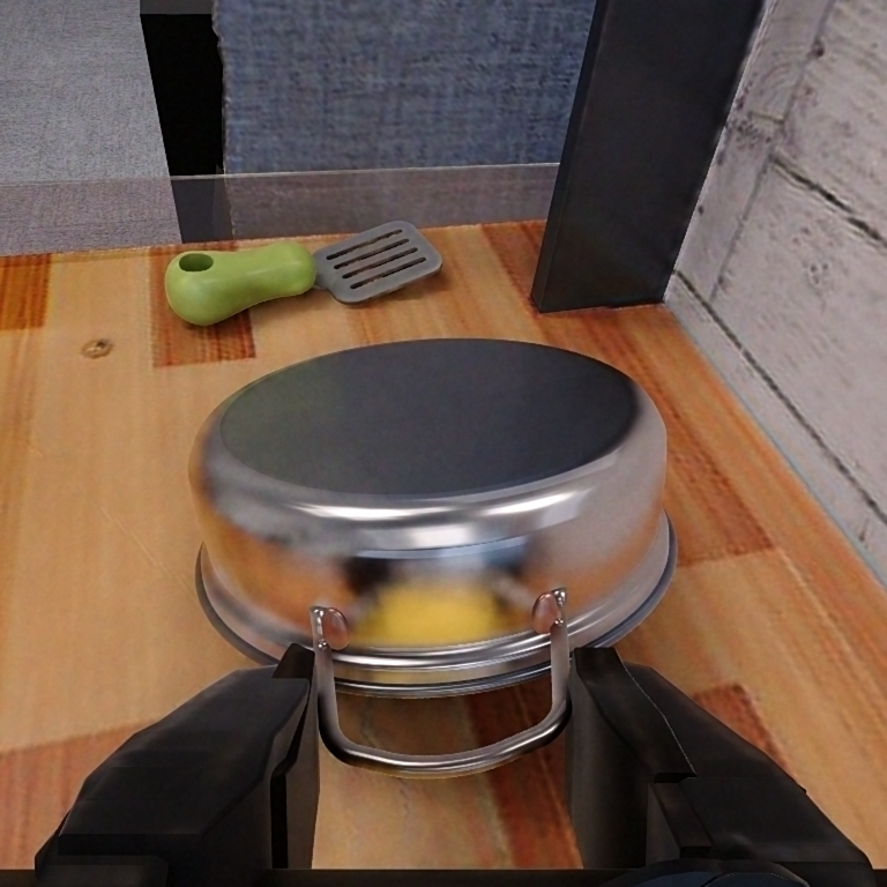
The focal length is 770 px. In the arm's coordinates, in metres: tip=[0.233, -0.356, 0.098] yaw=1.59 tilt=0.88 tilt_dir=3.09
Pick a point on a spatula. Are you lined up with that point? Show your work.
Spatula: pixel (193, 281)
Where the gripper would land if lowered straight down: (425, 826)
Offset right in the image: about -0.073 m
Offset up in the image: about 0.145 m
Image right, in the arm's axes = (cos(yaw), sin(yaw)) = (cos(1.59), sin(1.59)) = (-0.019, 1.000)
Image up, in the arm's axes = (-sin(yaw), cos(yaw)) = (-1.000, -0.019)
Move = offset right * image right + offset up * image up = -0.073 * (-0.019, 1.000) + 0.145 * (-1.000, -0.019) = (-0.144, -0.076) m
Goal = tip + move = (0.233, -0.356) + (-0.144, -0.076) = (0.089, -0.432) m
Length of the move = sqrt((-0.144)^2 + (-0.076)^2) = 0.163 m
Lined up (within 0.02 m)? 0.163 >= 0.02, so no
